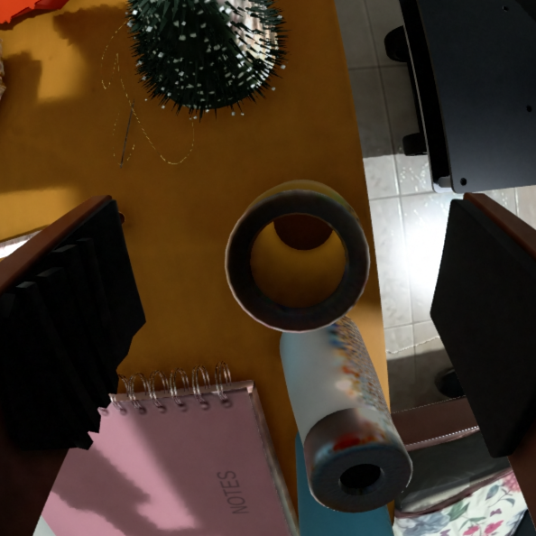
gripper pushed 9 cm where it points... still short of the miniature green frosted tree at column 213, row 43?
no
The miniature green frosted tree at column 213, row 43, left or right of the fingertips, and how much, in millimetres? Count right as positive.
-22
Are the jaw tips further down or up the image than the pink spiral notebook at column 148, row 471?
up
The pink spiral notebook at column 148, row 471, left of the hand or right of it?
left
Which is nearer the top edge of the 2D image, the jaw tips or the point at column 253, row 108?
the point at column 253, row 108
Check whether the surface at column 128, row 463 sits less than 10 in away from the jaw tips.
yes
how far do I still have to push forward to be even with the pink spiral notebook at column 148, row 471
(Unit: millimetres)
50
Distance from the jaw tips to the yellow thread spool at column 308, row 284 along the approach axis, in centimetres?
4.2
